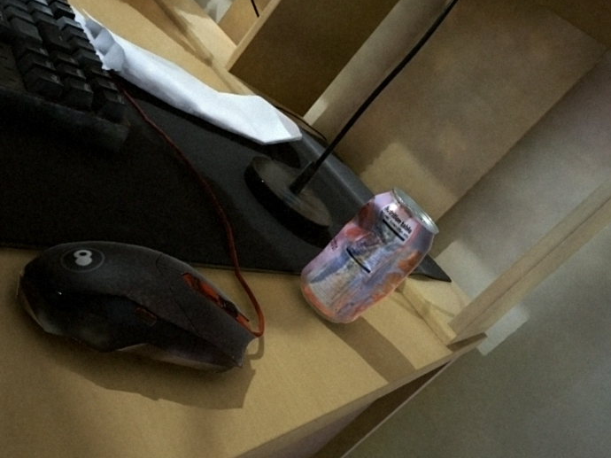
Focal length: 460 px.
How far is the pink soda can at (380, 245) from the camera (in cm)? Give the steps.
Physical size ≈ 13.0 cm
Edge pixels: (317, 311), (418, 206)
Apparent size = √((418 − 317)² + (311 − 206)²) = 146 px
Distance = focal length × physical size / apparent size = 460 × 13.0 / 146 = 41.0 cm
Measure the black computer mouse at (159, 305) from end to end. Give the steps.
Physical size ≈ 11.6 cm
Edge pixels: (18, 280), (248, 321)
Apparent size = √((248 − 18)² + (321 − 280)²) = 234 px
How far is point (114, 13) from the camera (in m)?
0.662
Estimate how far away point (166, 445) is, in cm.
20.1
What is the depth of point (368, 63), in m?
1.008
